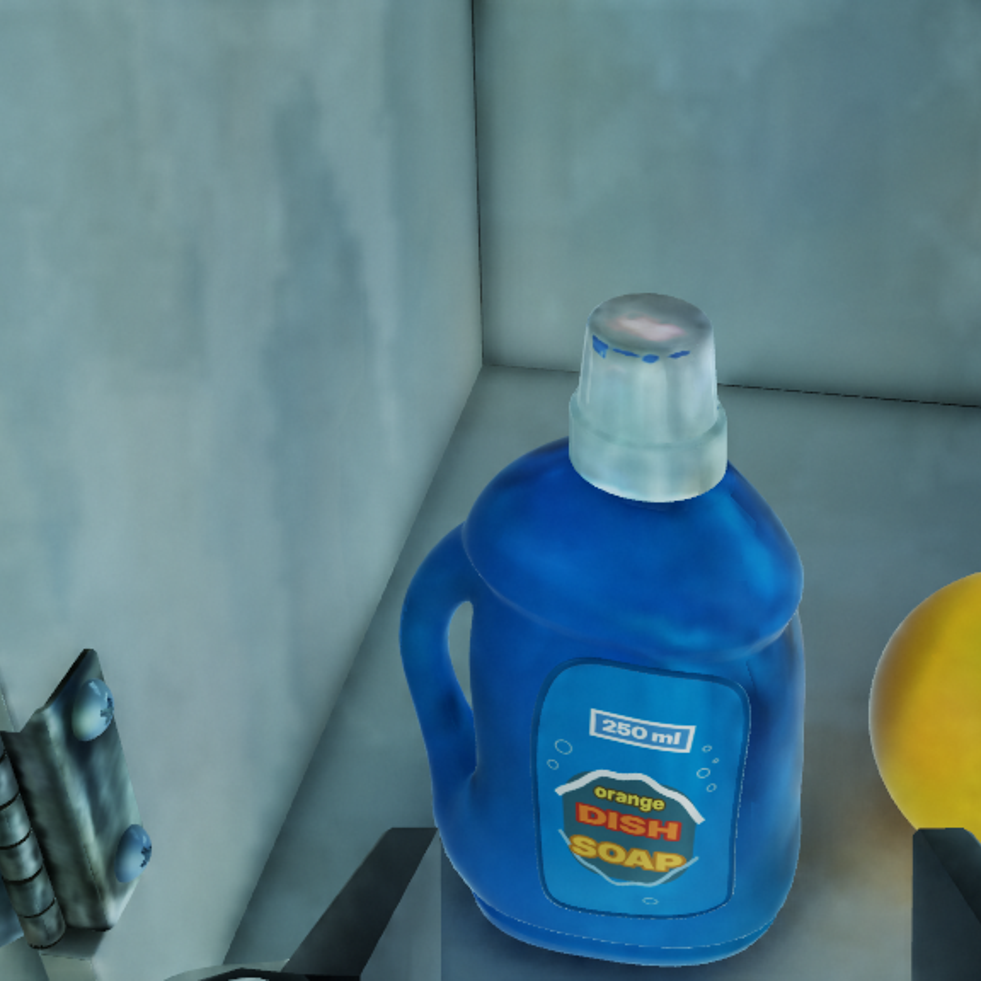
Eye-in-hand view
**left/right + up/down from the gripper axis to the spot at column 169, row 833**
3.2 inches to the left / 0.7 inches down

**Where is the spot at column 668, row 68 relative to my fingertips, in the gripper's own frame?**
0.5 inches to the right / 6.0 inches up / 9.9 inches forward

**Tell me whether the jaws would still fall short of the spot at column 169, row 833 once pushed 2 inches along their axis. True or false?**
true

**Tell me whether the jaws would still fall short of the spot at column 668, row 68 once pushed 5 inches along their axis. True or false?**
true

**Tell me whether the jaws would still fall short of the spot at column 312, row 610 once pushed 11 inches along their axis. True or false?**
false

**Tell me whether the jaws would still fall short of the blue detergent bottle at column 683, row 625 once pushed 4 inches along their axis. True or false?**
false

